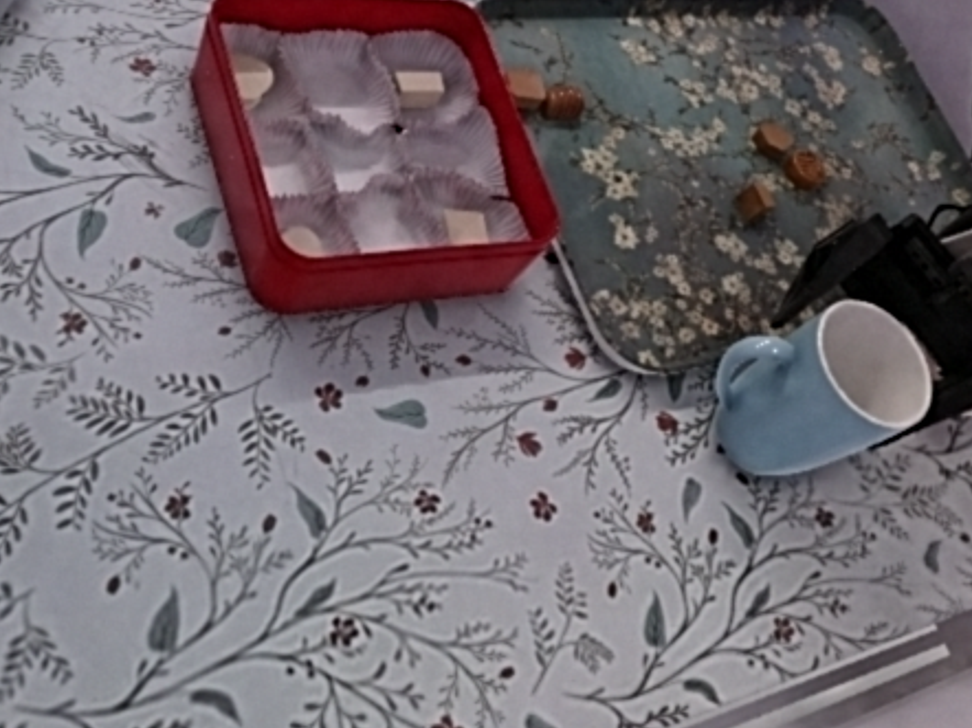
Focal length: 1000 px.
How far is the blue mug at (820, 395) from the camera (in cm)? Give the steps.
True span: about 8.1 cm
Endpoints: (795, 330), (844, 457)
Span in pixels = sqrt((844 - 795)^2 + (457 - 330)^2) = 136 px
Distance = focal length * true span / span in pixels = 1000 * 8.1 / 136 = 59.6 cm
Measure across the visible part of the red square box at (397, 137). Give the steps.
True span: about 19.6 cm
Endpoints: (211, 157), (523, 124)
Span in pixels = sqrt((523 - 211)^2 + (157 - 124)^2) = 314 px
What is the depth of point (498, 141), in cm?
65.3
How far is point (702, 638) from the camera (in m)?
0.600
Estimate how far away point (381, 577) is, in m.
0.541
